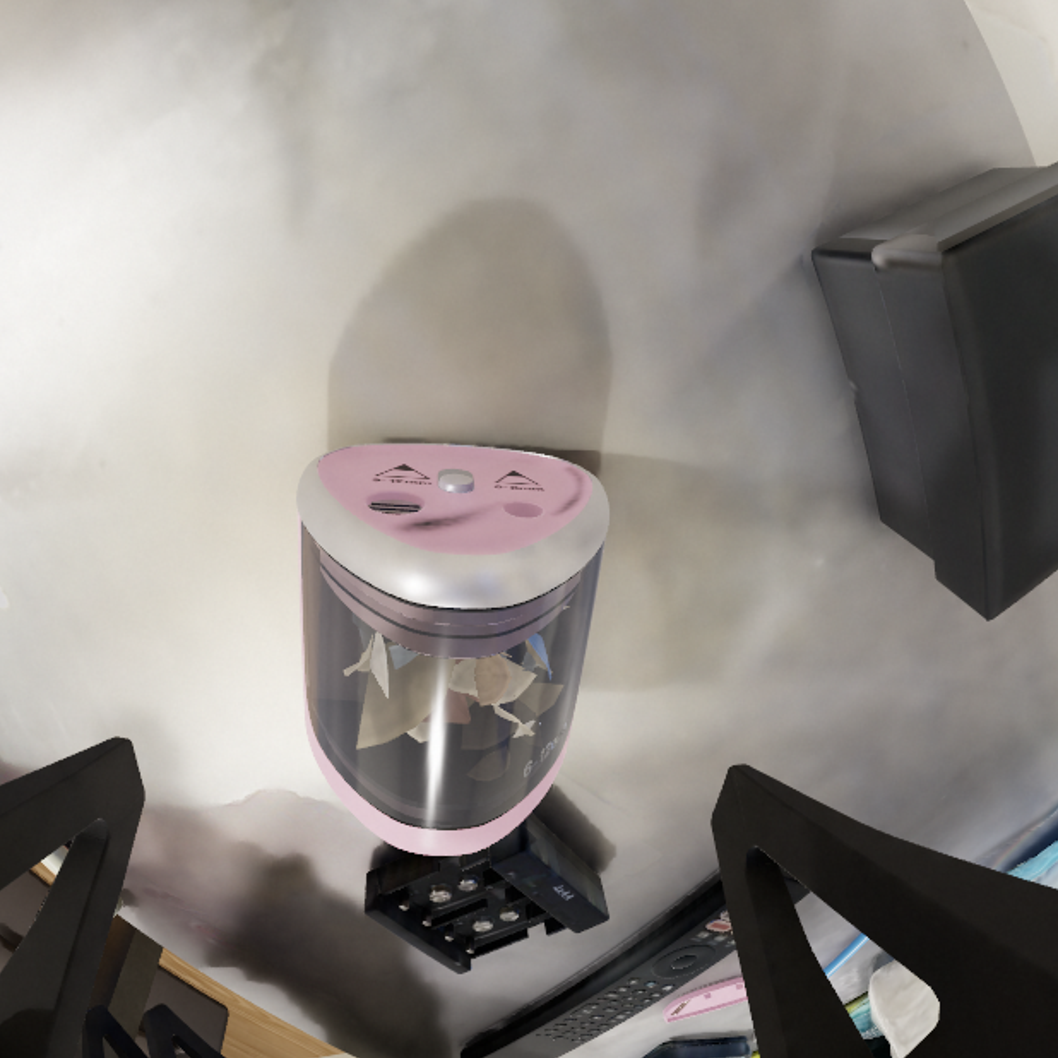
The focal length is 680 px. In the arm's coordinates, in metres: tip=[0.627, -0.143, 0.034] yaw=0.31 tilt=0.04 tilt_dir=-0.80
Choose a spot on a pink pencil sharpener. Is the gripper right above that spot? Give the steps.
Pink pencil sharpener: at (442, 529)
Going straight down, the gripper lands at: (430, 708)
Gap right in the picture ≈ 0.001 m
Gap up in the picture ≈ 0.029 m
Picture right, in the arm's axes = (cos(yaw), sin(yaw)) = (cos(0.31), sin(0.31)) = (0.952, 0.305)
Picture up, in the arm's axes = (-sin(yaw), cos(yaw)) = (-0.305, 0.952)
Move = gap right × picture right + gap up × picture up = 0.001 × (0.952, 0.305) + 0.029 × (-0.305, 0.952) = (-0.008, 0.028) m
Target = tip + move = (0.627, -0.143) + (-0.008, 0.028) = (0.619, -0.115) m
Distance to move = √((-0.008)² + 0.028²) = 0.029 m
Lined up (within 0.02 m)? 0.029 ≥ 0.02, so no
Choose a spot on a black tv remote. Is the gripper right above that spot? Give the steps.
Black tv remote: at (661, 968)
Going straight down, the gripper lands at: (430, 708)
Gap right in the picture ≈ 0.119 m
Gap up in the picture ≈ -0.225 m
Picture right, in the arm's axes = (cos(yaw), sin(yaw)) = (cos(0.31), sin(0.31)) = (0.952, 0.305)
Picture up, in the arm's axes = (-sin(yaw), cos(yaw)) = (-0.305, 0.952)
Move = gap right × picture right + gap up × picture up = 0.119 × (0.952, 0.305) + (-0.225) × (-0.305, 0.952) = (0.182, -0.178) m
Target = tip + move = (0.627, -0.143) + (0.182, -0.178) = (0.809, -0.321) m
Distance to move = √(0.182² + (-0.178)²) = 0.255 m
Lined up (within 0.02 m)? 0.255 ≥ 0.02, so no
